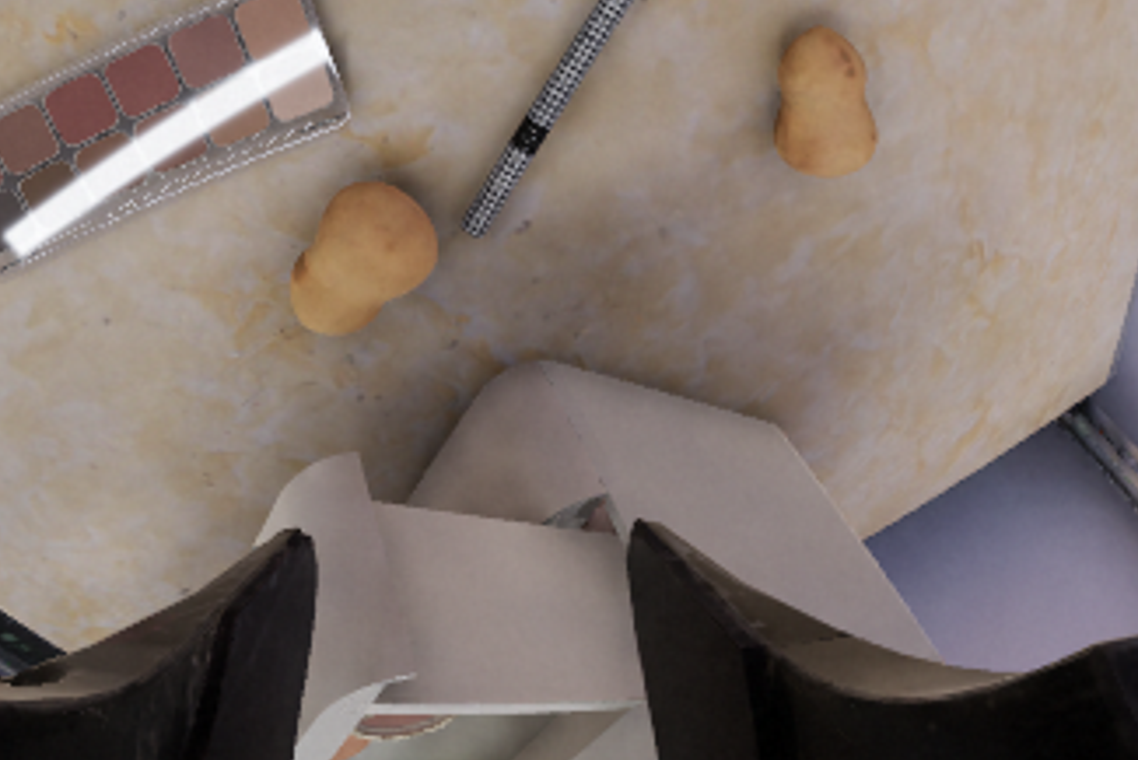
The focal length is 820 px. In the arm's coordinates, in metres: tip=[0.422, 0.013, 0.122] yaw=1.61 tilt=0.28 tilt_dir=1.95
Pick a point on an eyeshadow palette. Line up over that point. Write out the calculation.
Eyeshadow palette: pixel (22, 180)
Going straight down, the gripper lands at: (339, 146)
Gap right in the image: about -0.100 m
Gap up in the image: about 0.015 m (measured in the arm's xy plane; from this camera angle, the point appears below the landing spot)
Image right, in the arm's axes = (cos(yaw), sin(yaw)) = (cos(1.61), sin(1.61)) = (-0.039, 0.999)
Image up, in the arm's axes = (-sin(yaw), cos(yaw)) = (-0.999, -0.039)
Move = gap right * image right + gap up * image up = -0.100 * (-0.039, 0.999) + 0.015 * (-0.999, -0.039) = (-0.011, -0.100) m
Goal = tip + move = (0.422, 0.013) + (-0.011, -0.100) = (0.411, -0.087) m
Distance to move = sqrt((-0.011)^2 + (-0.100)^2) = 0.101 m
Lined up to begin with (within 0.02 m)? 0.101 >= 0.02, so no
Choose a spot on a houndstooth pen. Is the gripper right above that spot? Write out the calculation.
Houndstooth pen: pixel (540, 110)
Going straight down, the gripper lands at: (339, 146)
Gap right in the image: about 0.066 m
Gap up in the image: about 0.008 m
Image right, in the arm's axes = (cos(yaw), sin(yaw)) = (cos(1.61), sin(1.61)) = (-0.039, 0.999)
Image up, in the arm's axes = (-sin(yaw), cos(yaw)) = (-0.999, -0.039)
Move = gap right * image right + gap up * image up = 0.066 * (-0.039, 0.999) + 0.008 * (-0.999, -0.039) = (-0.011, 0.066) m
Goal = tip + move = (0.422, 0.013) + (-0.011, 0.066) = (0.411, 0.079) m
Distance to move = sqrt((-0.011)^2 + 0.066^2) = 0.067 m
Lined up (within 0.02 m)? 0.067 >= 0.02, so no
